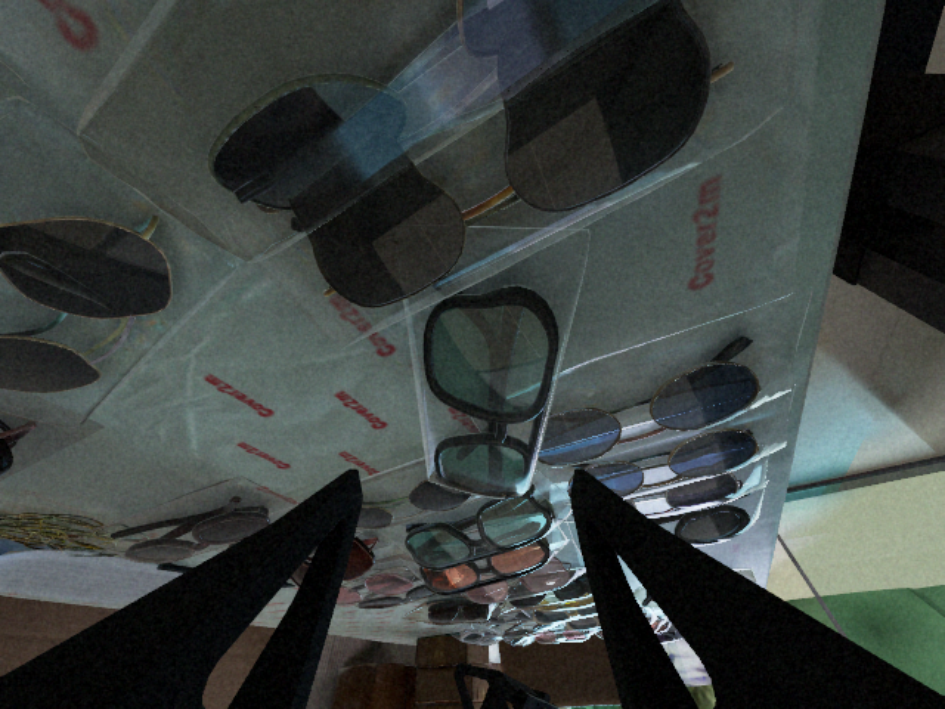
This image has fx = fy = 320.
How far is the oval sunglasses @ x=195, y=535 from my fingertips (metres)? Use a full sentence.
Right now, the oval sunglasses @ x=195, y=535 are 0.289 meters from the gripper tips.
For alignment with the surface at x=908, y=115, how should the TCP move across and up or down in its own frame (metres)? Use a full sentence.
The in-plane displacement from the gripper axis to the surface at x=908, y=115 amounts to 0.353 meters right and 0.160 meters up.
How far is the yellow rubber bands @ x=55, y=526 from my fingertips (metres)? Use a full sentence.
Right now, the yellow rubber bands are 0.439 meters from the gripper tips.
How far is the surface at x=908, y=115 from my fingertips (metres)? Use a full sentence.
Right now, the surface at x=908, y=115 is 0.450 meters from the gripper tips.
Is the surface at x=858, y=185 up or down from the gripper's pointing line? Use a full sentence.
For pointing at the surface at x=858, y=185, the required vertical shift in gripper coordinates is up.
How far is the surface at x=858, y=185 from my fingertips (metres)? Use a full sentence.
Right now, the surface at x=858, y=185 is 0.432 meters from the gripper tips.
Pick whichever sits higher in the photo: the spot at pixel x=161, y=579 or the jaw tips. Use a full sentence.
In the photo, the jaw tips appear higher than the spot at pixel x=161, y=579.
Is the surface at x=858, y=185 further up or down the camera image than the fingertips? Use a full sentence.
In the camera image, the surface at x=858, y=185 appears further up.
